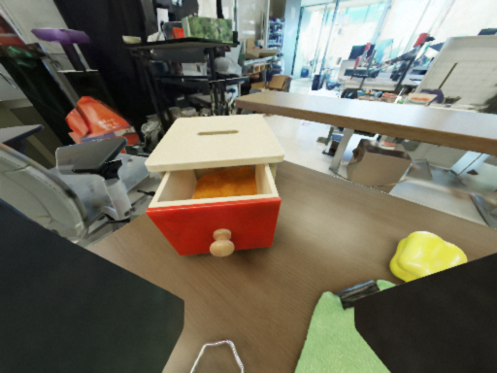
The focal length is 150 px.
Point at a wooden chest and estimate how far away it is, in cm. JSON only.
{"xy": [190, 136], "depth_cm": 20.1}
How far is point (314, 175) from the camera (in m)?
0.32
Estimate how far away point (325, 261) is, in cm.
18.5
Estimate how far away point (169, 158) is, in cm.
15.8
